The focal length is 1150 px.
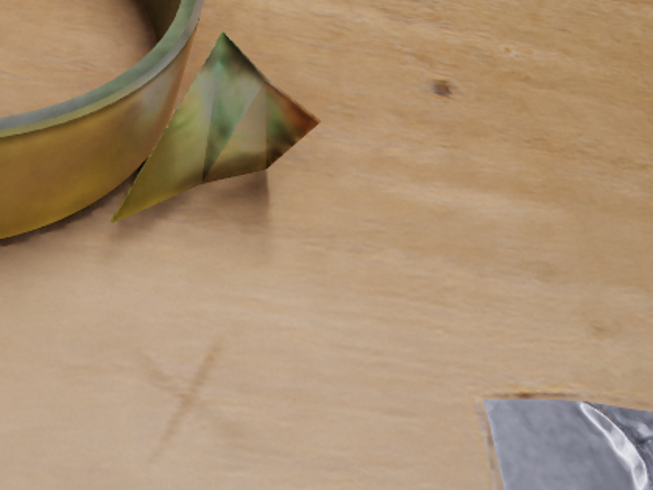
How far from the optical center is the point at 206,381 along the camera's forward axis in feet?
0.530

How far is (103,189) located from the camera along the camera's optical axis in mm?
170

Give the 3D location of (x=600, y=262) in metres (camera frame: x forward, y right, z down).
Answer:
(0.198, 0.046, 0.003)

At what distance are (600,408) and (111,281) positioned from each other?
0.250 feet

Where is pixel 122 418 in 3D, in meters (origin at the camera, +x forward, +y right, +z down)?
(0.154, -0.027, 0.023)

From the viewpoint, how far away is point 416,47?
218 mm

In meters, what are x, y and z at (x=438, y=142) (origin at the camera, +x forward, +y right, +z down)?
(0.204, 0.020, -0.018)

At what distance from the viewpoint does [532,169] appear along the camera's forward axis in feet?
0.680

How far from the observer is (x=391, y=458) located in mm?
164

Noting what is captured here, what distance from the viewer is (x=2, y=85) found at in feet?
0.596

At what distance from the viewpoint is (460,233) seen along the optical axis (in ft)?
0.632

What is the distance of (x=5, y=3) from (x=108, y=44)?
19 millimetres

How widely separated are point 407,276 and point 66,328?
55 millimetres

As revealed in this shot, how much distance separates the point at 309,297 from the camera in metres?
0.176

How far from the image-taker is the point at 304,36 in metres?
0.210
